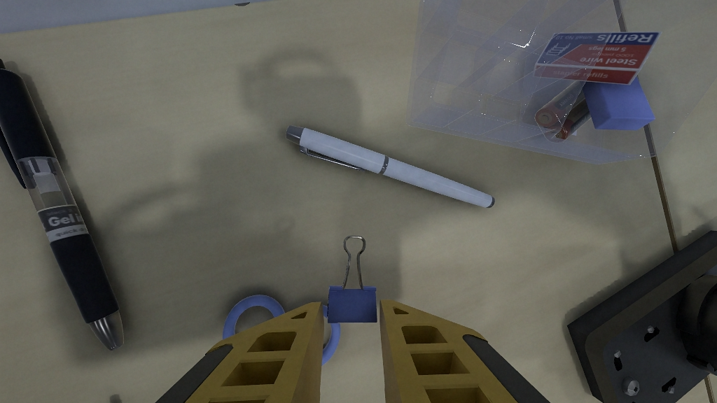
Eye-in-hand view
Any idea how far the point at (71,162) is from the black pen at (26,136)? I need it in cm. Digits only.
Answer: 1.6
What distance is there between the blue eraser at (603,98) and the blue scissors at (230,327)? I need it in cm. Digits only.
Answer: 26.0
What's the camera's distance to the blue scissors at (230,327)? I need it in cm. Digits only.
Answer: 12.2
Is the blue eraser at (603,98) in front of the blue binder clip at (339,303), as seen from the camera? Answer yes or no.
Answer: No
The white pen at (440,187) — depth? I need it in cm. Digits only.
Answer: 14.3
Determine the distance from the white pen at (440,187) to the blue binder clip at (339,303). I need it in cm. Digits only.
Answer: 9.5
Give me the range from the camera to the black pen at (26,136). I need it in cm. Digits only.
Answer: 10.3
